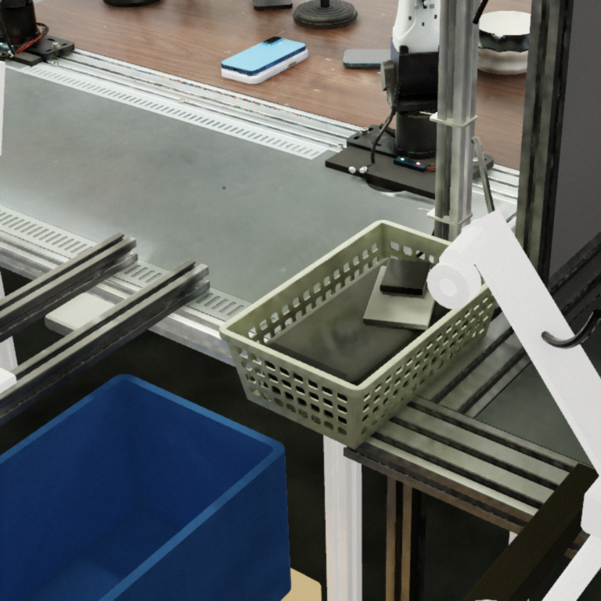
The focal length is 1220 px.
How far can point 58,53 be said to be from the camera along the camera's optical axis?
6.642 ft

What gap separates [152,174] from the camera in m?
1.65

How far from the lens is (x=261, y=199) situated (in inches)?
62.03

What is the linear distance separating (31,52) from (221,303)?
85.0 cm

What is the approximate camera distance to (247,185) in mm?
1613

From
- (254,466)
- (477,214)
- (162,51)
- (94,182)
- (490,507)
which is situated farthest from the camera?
(162,51)

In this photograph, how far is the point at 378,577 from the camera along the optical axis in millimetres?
2052

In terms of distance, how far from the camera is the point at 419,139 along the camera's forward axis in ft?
5.31

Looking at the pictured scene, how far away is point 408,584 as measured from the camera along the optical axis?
125.6cm

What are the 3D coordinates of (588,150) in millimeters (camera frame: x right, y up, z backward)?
(322, 168, -1369)

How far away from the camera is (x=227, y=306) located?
1.36 meters

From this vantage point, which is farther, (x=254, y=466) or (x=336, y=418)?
(x=254, y=466)

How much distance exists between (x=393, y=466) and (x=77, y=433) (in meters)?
0.35

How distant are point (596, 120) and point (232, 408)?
4.147 ft

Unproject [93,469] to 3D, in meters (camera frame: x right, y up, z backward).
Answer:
(-0.225, -0.184, -1.331)

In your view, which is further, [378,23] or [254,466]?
[378,23]

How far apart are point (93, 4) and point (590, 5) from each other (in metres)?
1.24
